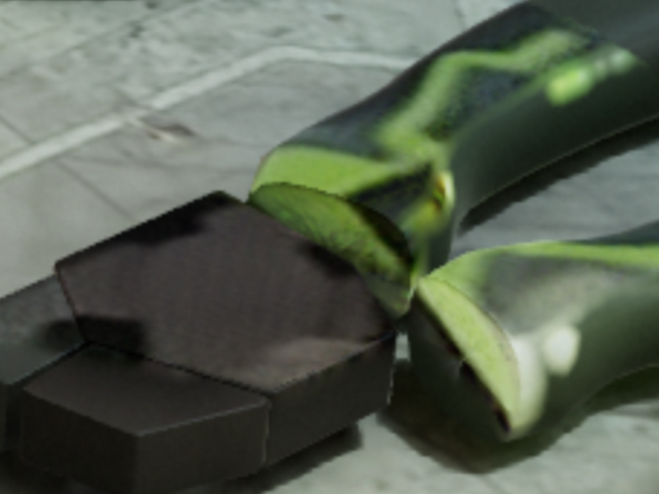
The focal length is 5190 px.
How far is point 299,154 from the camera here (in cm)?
72.3

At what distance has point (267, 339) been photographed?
695 mm

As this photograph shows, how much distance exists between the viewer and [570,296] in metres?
0.704

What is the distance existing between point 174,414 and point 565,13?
110mm

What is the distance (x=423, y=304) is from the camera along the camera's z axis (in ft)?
2.328

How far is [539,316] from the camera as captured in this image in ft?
2.294

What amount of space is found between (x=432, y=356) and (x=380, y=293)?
15 mm

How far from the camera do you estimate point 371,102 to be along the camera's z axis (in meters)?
0.737

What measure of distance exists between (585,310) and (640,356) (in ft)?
0.050

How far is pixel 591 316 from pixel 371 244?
3.4cm

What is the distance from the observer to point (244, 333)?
69.6 centimetres

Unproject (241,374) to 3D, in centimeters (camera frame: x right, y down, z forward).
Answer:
(-1.2, 1.7, 68.8)

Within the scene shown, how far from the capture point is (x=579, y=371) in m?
0.703

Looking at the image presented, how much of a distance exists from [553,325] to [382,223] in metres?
0.031

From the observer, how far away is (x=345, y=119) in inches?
28.80

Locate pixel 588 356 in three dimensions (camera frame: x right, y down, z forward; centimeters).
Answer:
(3.5, 1.5, 70.4)

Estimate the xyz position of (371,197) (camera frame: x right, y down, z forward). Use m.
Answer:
(0.006, -0.007, 0.716)
